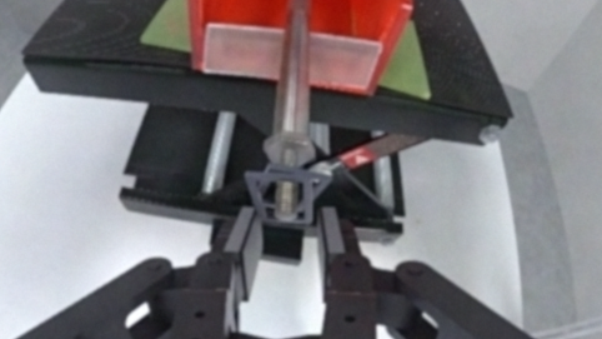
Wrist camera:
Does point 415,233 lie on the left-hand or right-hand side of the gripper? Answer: right
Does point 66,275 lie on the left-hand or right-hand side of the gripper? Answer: left
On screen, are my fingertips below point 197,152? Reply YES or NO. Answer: YES
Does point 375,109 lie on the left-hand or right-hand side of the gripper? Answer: right
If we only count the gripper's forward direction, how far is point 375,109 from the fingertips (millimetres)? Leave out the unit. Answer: 110
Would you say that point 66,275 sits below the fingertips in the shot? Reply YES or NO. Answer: YES
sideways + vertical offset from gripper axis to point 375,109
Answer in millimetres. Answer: 55 to the right; 34 up
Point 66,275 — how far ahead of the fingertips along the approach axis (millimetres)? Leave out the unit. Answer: 168
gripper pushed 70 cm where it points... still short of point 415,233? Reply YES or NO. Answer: NO
